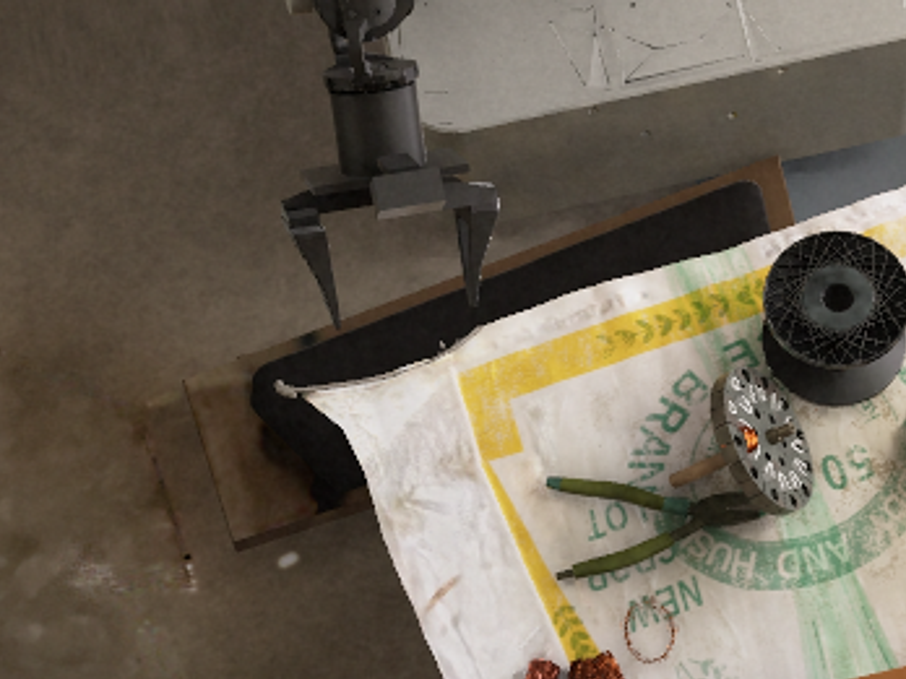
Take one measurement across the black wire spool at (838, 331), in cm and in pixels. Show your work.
Physical size ≈ 14.6 cm
Edges: (838, 232), (838, 408)
Size in the image = 408 − 232 = 176 px
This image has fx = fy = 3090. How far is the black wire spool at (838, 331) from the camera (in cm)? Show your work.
Distance = focal length × physical size ÷ size in the image = 3090 × 14.6 ÷ 176 = 256.3 cm
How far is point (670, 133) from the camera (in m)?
2.795
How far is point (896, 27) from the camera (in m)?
2.741
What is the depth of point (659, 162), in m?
2.841
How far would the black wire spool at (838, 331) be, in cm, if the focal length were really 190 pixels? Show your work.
Distance = focal length × physical size ÷ size in the image = 190 × 14.6 ÷ 176 = 15.8 cm
